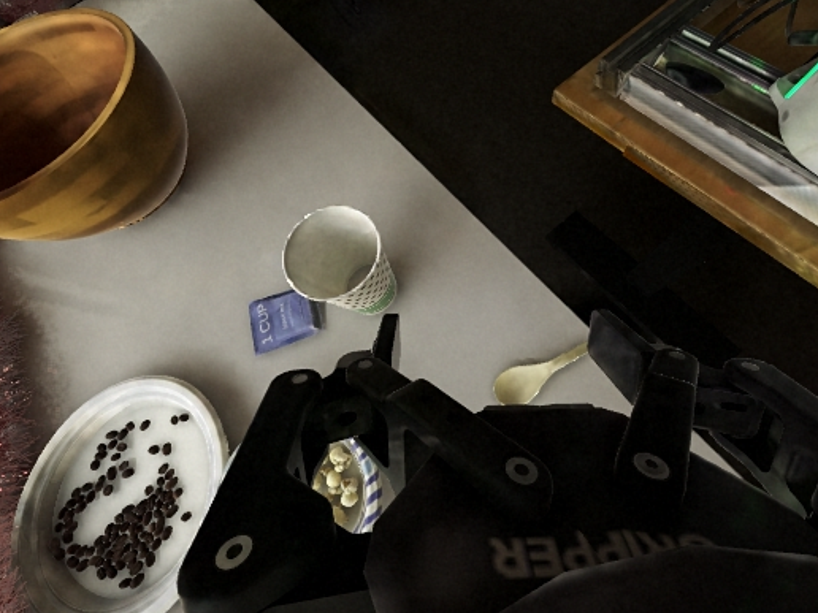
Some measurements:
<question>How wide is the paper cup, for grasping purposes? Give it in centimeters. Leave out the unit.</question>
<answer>9.8</answer>
